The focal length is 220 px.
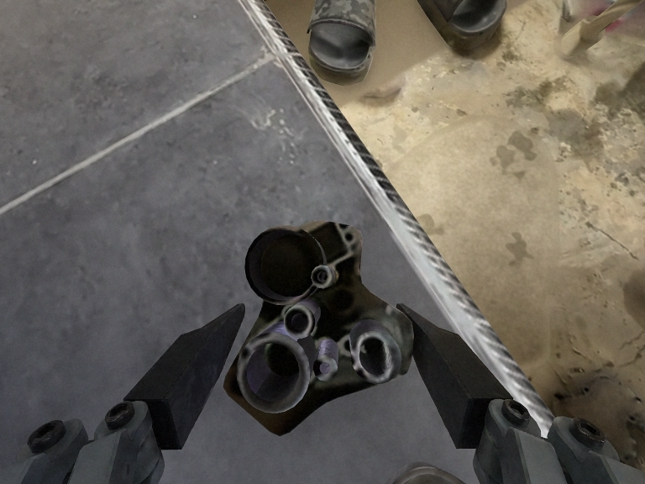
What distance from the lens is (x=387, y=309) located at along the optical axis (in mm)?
98

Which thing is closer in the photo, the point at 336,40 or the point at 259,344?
the point at 259,344

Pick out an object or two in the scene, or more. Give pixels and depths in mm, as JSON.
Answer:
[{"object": "grey camo slide sandal", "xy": [343, 20], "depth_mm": 336}]

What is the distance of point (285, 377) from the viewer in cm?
9.7

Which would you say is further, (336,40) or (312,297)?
(336,40)

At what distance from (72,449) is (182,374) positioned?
2.3 cm

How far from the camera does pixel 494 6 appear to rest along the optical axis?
14.03 inches

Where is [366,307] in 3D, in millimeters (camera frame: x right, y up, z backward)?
(20, -30, -99)

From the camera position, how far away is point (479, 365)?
7.1cm

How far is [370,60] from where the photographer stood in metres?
0.364

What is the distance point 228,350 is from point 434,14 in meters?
0.565

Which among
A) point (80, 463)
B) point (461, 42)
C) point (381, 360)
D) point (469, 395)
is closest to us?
point (80, 463)

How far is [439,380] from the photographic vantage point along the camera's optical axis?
76 millimetres

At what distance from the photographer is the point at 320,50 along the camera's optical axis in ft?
1.205

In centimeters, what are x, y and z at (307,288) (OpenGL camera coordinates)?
(-0.7, -2.2, -10.3)

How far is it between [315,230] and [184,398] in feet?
0.251

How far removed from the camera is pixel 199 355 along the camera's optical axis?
0.076 meters

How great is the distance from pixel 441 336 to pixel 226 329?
0.089 metres
